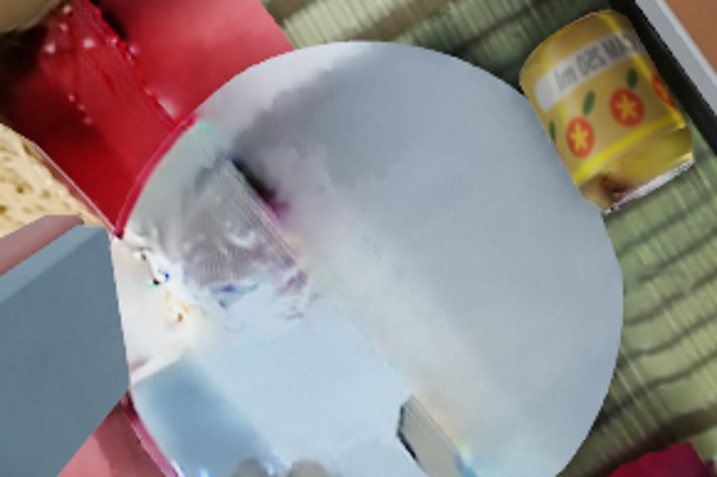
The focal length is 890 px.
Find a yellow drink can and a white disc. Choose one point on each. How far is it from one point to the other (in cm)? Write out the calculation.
Yellow drink can: pixel (616, 124), depth ≈ 44.5 cm
White disc: pixel (302, 436), depth ≈ 47.1 cm
Gap across the image ≈ 22.8 cm
Depth gap = 47.1 − 44.5 = 2.6 cm
Straight-line distance = √(gap across the image² + depth gap²) = √(22.8² + 2.6²) = 22.9 cm
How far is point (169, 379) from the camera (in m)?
0.451
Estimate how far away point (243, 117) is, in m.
0.455
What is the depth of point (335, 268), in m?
0.473
